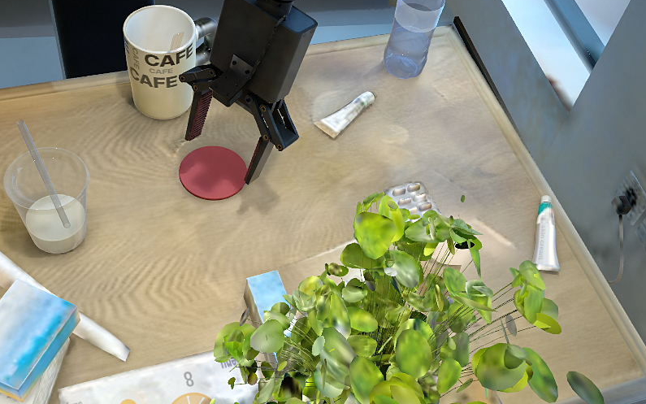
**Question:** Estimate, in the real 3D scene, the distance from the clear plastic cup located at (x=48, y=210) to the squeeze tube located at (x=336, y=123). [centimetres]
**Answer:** Approximately 42.6 cm.

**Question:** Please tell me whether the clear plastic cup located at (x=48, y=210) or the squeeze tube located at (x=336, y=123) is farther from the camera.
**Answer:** It's the squeeze tube.

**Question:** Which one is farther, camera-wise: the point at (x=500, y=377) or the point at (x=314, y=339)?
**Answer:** Probably the point at (x=314, y=339).

